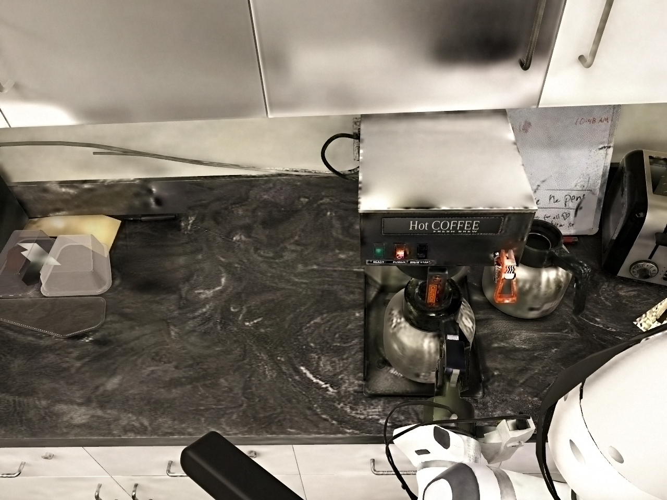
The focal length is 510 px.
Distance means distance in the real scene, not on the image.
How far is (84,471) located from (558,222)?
3.808ft

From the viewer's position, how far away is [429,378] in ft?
3.01

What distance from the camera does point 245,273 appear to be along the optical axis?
1162 mm

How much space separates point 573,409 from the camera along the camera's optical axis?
1.352 feet

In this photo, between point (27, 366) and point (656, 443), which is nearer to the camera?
point (656, 443)

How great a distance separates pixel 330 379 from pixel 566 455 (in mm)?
588

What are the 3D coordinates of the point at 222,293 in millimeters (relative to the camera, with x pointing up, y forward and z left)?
(-96, 1124, 245)

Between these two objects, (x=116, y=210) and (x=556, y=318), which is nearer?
(x=556, y=318)

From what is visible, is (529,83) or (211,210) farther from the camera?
(211,210)

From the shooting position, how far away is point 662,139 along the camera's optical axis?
116.0 centimetres

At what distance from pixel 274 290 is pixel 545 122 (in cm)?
68.3

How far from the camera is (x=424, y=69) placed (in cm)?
70.6

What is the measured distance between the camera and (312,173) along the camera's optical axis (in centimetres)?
121.0

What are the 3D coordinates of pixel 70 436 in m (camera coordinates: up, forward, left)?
(-0.333, 0.912, 0.469)

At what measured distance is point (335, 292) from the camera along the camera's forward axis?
1.11m

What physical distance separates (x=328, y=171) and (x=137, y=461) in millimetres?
748

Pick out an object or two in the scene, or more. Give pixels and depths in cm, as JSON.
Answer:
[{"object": "clear plastic container", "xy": [73, 254], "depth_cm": 115.5}, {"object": "clear plastic lid", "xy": [73, 312], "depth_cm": 110.6}]

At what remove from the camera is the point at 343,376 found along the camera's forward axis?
0.97m
